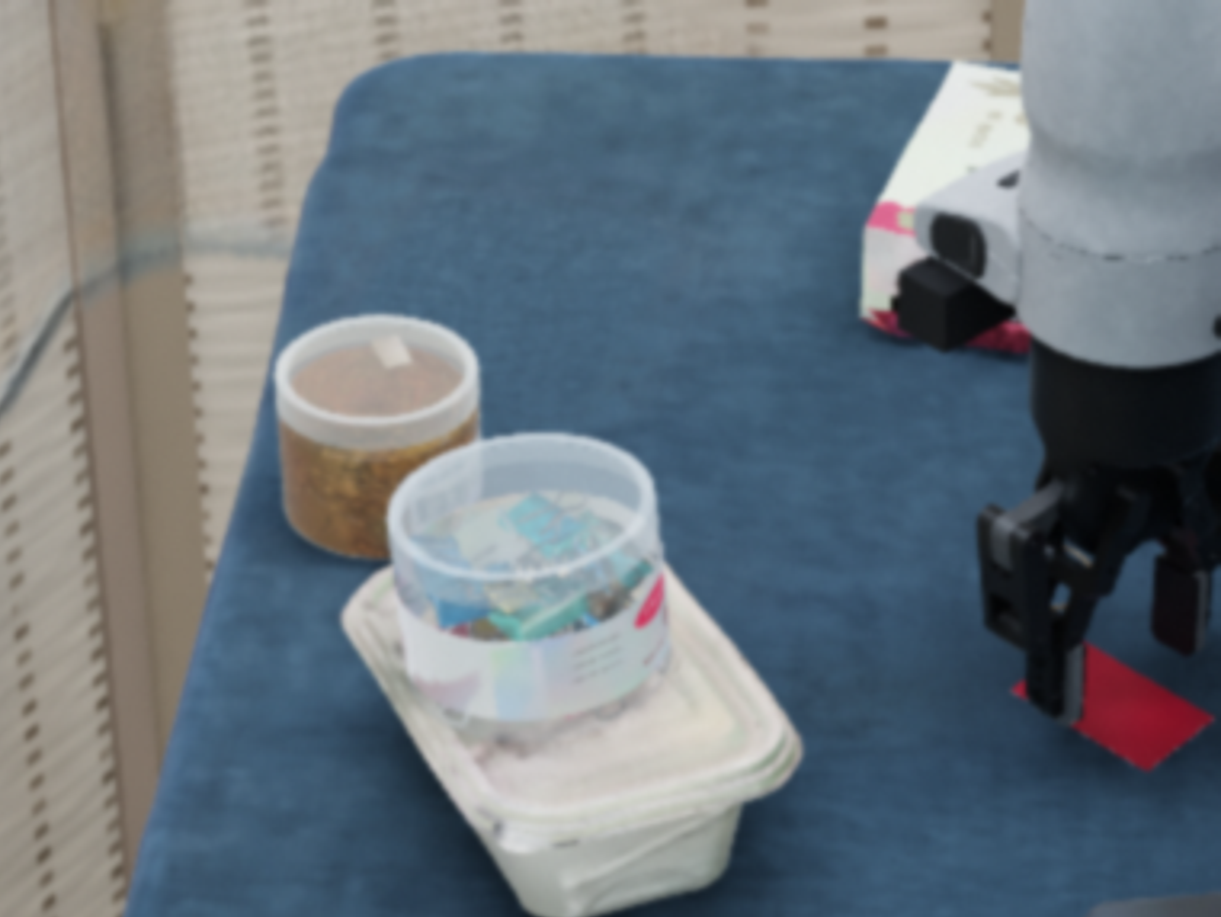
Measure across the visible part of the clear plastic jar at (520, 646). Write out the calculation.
True size: about 9.8 cm
Edges: (404, 664), (669, 625)
Size in the image = sqrt((669 - 404)^2 + (664 - 625)^2) = 268 px
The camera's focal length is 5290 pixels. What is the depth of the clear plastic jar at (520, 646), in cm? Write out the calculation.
Depth = focal length * true size / size in the image = 5290 * 9.8 / 268 = 193.4 cm
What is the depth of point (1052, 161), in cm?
189.0
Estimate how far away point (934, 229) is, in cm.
197.0
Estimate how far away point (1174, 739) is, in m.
2.028
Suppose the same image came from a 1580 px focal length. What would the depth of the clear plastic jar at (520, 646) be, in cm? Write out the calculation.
Depth = focal length * true size / size in the image = 1580 * 9.8 / 268 = 57.8 cm
